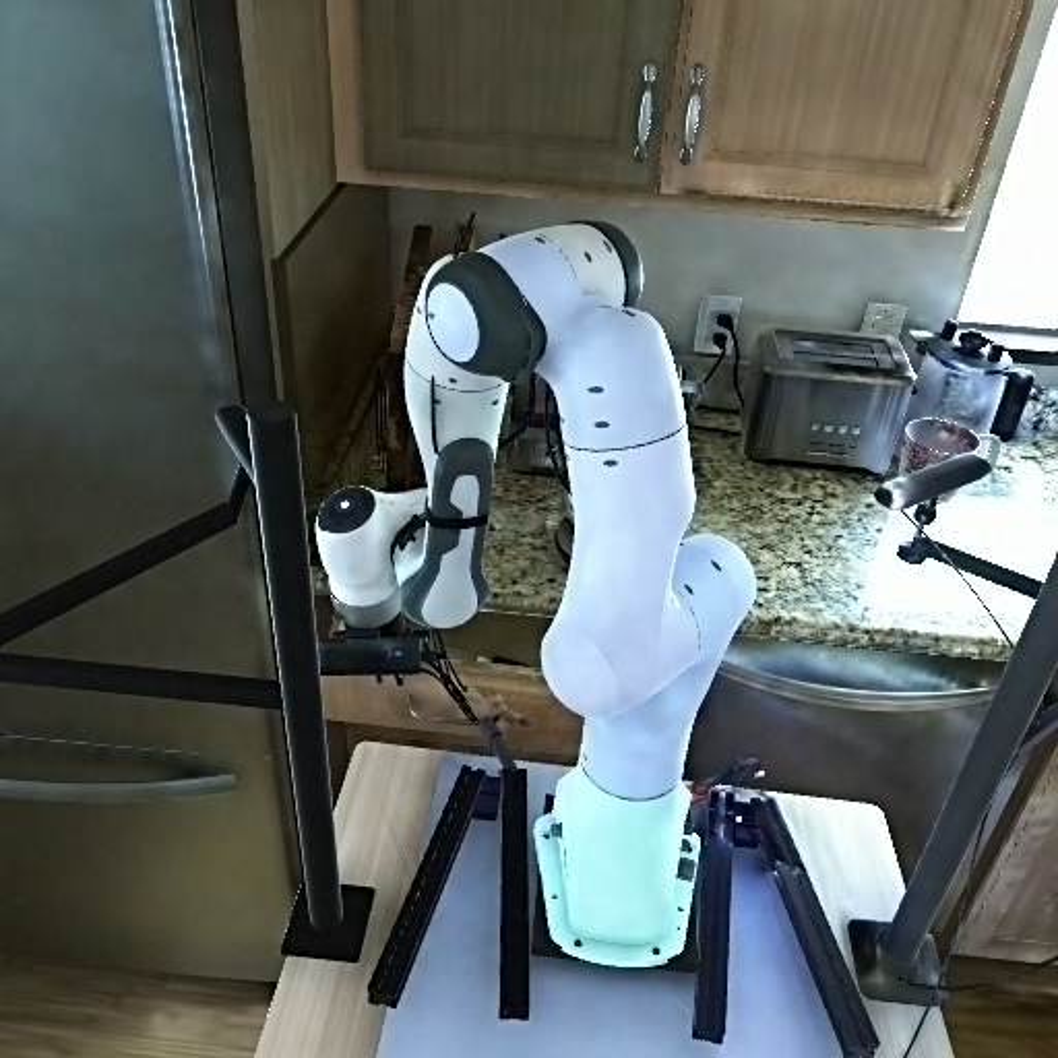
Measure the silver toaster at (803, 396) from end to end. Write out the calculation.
True span ≈ 27.6 cm
Opposite edges: (744, 391), (906, 407)
Span in the image = √((906 − 744)² + (407 − 391)²) = 163 px
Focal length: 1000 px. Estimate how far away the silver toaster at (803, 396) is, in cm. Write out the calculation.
Distance from the camera = focal length × true span ÷ span in the image = 1000 × 27.6 ÷ 163 = 169.3 cm
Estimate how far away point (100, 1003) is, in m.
1.853
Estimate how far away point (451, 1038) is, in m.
1.000
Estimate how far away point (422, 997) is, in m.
1.033
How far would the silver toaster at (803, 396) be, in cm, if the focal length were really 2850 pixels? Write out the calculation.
Distance from the camera = focal length × true span ÷ span in the image = 2850 × 27.6 ÷ 163 = 482.6 cm
